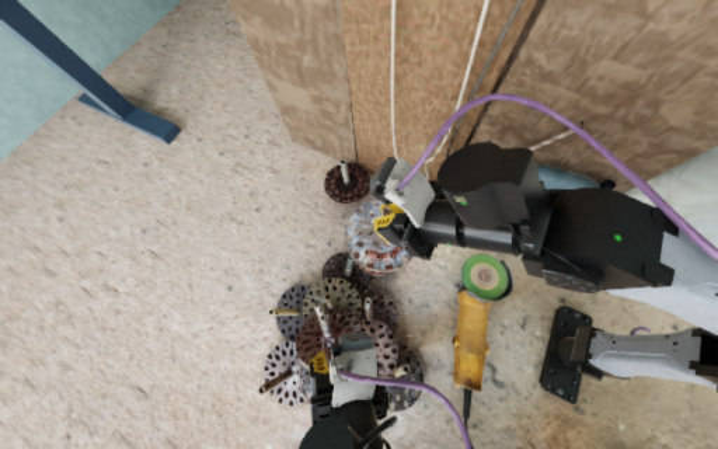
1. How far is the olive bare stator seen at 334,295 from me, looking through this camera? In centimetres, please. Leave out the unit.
62.5
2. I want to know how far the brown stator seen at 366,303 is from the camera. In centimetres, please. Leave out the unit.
55.5
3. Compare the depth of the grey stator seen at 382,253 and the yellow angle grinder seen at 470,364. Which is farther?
yellow angle grinder
